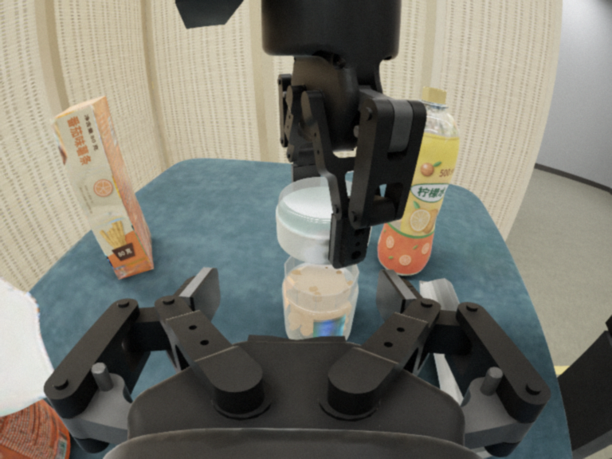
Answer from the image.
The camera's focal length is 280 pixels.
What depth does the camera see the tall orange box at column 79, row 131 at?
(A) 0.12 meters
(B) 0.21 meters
(B)
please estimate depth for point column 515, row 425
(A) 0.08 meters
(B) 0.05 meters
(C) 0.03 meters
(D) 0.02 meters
(B)
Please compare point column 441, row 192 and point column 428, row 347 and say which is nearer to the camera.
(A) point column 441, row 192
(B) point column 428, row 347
(B)
